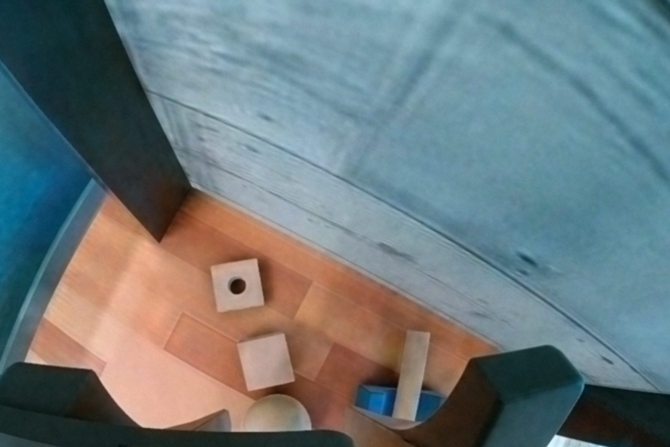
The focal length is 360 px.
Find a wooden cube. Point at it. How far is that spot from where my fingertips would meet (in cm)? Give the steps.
Where the fingertips would meet: pixel (287, 415), depth ≈ 15.3 cm
Wooden cube: pixel (267, 359), depth ≈ 20.3 cm
Forward = object depth − fingertip depth = 20.3 − 15.3 = 5.0 cm
Right of the fingertips ≈ -1.2 cm
Down from the fingertips ≈ -1.2 cm
Distance = √(forward² + right² + down²) = √(5.0² + (-1.2)² + (-1.2)²) = 5.3 cm
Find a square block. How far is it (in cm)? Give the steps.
Location: (222, 273)
Opposite edges: (233, 261), (241, 309)
Apparent size = √((241 − 233)² + (309 − 261)²) = 49 px
Real size ≈ 3.0 cm
Distance from the camera = focal length × real size / apparent size = 360 × 3.0 / 49 = 22.0 cm
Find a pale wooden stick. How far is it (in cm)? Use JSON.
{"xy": [405, 406], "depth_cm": 20.8}
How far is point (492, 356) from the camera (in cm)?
5.1
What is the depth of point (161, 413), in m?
0.220
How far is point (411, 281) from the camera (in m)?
0.205
